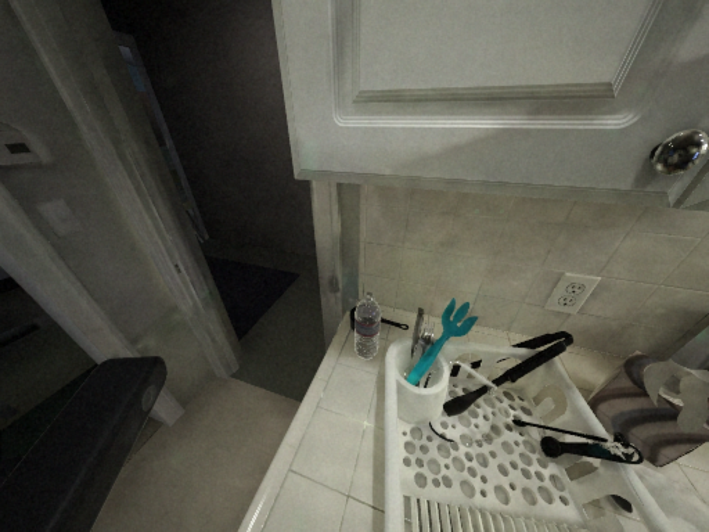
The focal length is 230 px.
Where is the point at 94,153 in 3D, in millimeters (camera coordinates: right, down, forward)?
(-901, -392, 783)

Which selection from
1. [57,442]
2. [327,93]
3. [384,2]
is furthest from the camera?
[327,93]

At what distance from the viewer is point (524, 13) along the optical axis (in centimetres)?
16.7

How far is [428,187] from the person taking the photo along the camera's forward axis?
25.1 cm

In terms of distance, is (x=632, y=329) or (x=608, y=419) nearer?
(x=608, y=419)

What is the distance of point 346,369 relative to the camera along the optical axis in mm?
562

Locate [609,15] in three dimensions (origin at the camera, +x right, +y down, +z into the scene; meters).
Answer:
(0.177, -0.173, 0.156)

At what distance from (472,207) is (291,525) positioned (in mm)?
671

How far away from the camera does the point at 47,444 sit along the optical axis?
0.11 meters

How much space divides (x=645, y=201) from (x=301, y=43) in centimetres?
34.9

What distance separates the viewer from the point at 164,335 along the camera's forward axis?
1153 mm

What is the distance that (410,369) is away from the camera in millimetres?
489

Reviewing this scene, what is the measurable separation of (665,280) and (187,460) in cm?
188.7

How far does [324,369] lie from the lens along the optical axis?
1.836 ft

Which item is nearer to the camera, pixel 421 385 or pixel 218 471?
pixel 421 385

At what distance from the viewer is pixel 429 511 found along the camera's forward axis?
0.36 metres

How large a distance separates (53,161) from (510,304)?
1.46 m
